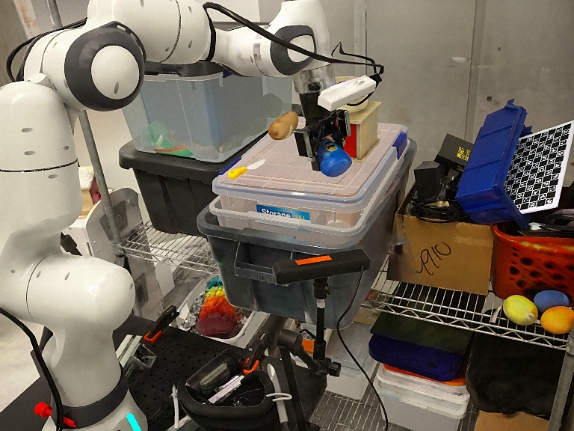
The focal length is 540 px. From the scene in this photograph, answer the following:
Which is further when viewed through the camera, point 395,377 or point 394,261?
point 395,377

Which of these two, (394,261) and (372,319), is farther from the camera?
(372,319)

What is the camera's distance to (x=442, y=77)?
84.74 inches

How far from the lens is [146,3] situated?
77.5cm

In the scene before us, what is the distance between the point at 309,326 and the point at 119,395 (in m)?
0.990

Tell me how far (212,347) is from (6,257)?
0.591 meters

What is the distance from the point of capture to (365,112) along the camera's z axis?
132.5cm

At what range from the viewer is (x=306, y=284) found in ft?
4.123

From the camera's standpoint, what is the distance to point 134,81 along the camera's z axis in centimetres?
72.3

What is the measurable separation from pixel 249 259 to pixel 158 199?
0.534 m

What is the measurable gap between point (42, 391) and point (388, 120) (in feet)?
5.602

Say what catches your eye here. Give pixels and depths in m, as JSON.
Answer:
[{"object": "blue bin", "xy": [495, 148], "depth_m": 1.302}]

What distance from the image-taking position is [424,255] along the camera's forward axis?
54.70 inches

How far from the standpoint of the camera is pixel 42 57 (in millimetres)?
734

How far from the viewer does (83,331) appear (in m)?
0.766

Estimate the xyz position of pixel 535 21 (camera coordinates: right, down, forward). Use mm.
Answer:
(888, -693, 1928)

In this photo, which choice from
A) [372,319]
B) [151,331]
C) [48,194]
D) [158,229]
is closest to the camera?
[48,194]

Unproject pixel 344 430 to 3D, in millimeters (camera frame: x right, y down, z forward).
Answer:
(198, 745, 1872)
